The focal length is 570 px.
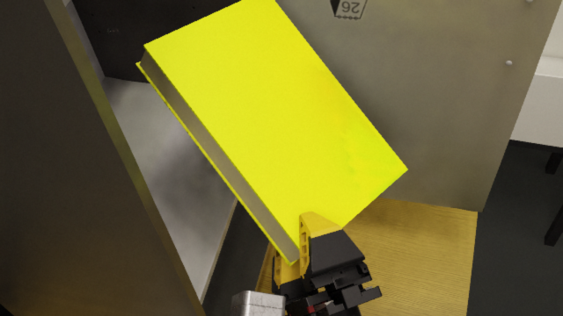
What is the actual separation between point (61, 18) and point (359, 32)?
1.537ft

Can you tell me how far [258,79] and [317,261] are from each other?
205 millimetres

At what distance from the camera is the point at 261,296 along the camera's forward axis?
50.7 cm

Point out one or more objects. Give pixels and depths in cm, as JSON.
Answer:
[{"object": "yellow book", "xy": [243, 60], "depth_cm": 60.9}]

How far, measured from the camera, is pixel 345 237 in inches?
21.42

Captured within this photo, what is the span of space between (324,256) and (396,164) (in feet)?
0.55

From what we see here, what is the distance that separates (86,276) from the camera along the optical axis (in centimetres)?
63.3

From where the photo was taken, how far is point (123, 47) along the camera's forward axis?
0.90m

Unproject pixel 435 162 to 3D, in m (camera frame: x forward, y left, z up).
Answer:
(0.899, -0.242, -0.008)

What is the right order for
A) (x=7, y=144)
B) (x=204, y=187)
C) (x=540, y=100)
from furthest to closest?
(x=540, y=100), (x=204, y=187), (x=7, y=144)

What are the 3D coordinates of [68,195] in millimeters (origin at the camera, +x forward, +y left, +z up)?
(487, 181, -32)

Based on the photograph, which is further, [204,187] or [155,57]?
[204,187]

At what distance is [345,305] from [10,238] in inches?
13.83

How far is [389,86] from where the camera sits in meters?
0.79

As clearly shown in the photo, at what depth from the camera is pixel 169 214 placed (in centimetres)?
78.5

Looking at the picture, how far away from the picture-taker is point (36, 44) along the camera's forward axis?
13.35 inches

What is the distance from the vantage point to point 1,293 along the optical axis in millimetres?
768

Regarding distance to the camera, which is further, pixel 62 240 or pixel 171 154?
pixel 171 154
